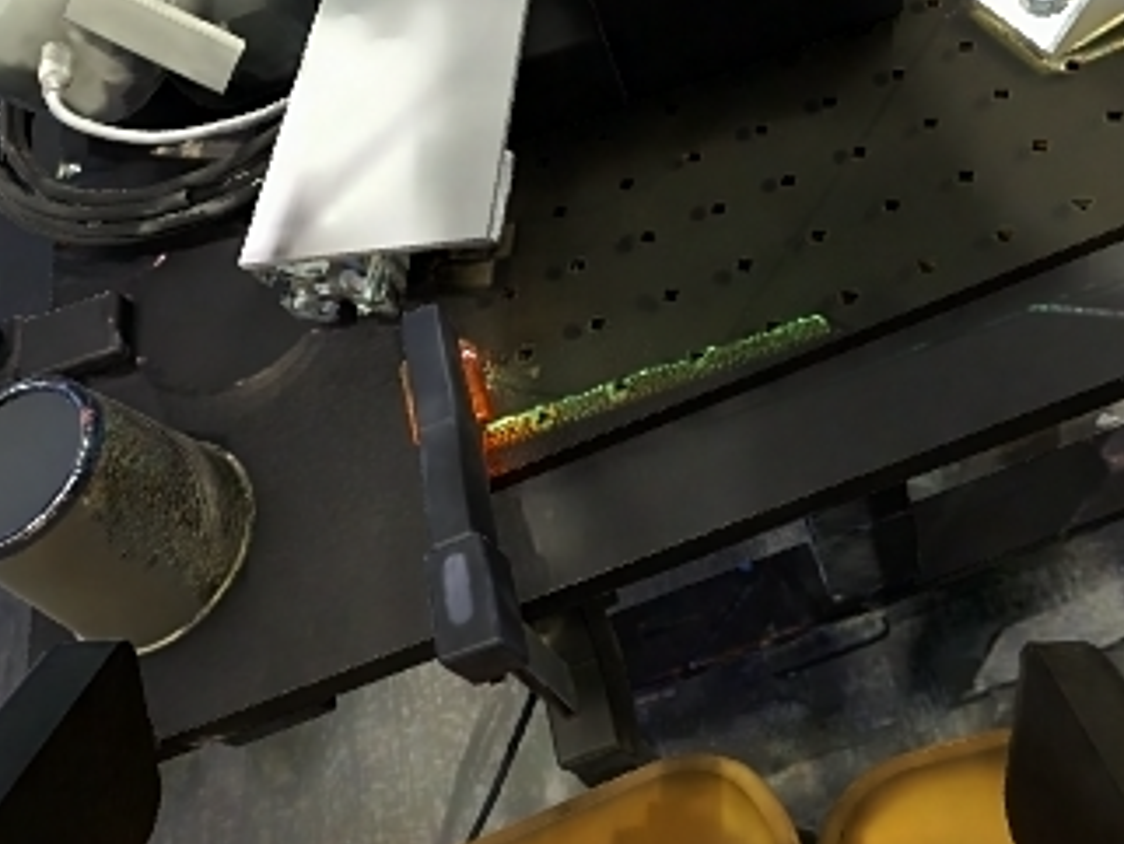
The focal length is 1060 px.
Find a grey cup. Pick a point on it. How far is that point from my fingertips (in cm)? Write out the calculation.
Where the fingertips would meet: at (591, 637), depth ~ 11.5 cm
Grey cup: at (180, 513), depth ~ 31.6 cm
Forward = object depth - fingertip depth = 31.6 - 11.5 = 20.1 cm
Right of the fingertips ~ -13.1 cm
Down from the fingertips ~ 3.0 cm
Total distance = sqrt(forward**2 + right**2 + down**2) = sqrt(20.1**2 + (-13.1)**2 + 3.0**2) = 24.2 cm
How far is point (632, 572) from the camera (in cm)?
31.4
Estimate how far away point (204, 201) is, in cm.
41.7
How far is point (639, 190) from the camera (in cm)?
37.0
